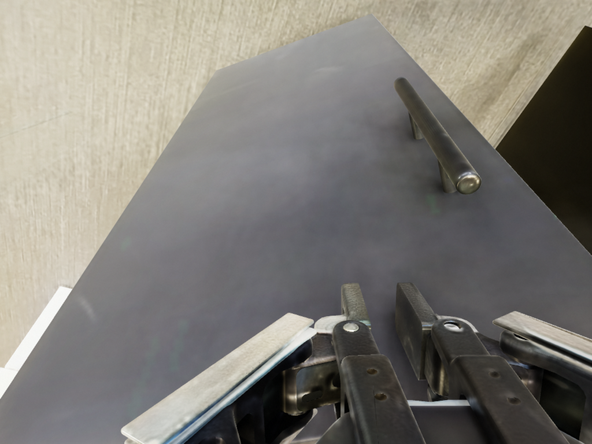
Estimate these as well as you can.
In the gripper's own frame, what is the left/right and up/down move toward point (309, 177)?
2.8 centimeters left, 3.5 centimeters up
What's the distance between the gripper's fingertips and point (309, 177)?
15.4 centimeters
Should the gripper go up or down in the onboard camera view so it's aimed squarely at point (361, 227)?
up
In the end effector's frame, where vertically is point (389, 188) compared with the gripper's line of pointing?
3.4 centimeters up
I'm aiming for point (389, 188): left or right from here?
right
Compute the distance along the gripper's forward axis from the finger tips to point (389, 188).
10.0 centimeters
